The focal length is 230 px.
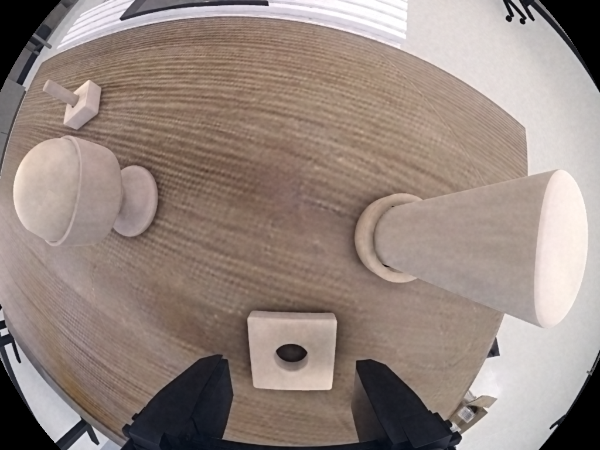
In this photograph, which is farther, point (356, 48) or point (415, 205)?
point (356, 48)

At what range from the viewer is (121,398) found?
0.362 feet

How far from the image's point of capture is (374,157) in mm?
111

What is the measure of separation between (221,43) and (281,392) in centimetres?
22.6

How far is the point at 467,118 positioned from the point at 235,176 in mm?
152

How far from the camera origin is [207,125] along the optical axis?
110mm

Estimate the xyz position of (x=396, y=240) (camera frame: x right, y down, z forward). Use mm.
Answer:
(33, 5, 72)

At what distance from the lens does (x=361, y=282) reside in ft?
0.363

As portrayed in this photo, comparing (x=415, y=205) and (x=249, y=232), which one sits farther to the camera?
(x=249, y=232)

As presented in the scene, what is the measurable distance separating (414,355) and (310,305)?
76mm

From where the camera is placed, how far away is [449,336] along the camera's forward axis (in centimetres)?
11.1

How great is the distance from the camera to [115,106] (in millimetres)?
110

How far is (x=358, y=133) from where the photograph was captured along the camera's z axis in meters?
0.110

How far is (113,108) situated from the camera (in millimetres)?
110

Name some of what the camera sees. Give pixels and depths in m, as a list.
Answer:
- wooden egg cup (133, 196): 0.099 m
- tall thick wooden cylinder (482, 238): 0.032 m
- wooden square plate (318, 369): 0.099 m
- light wooden ring (369, 224): 0.094 m
- wooden ball (50, 191): 0.041 m
- thin wooden cylinder (75, 101): 0.091 m

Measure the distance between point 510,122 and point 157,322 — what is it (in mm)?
292

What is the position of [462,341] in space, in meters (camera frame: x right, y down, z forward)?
(0.109, 0.079, 0.111)
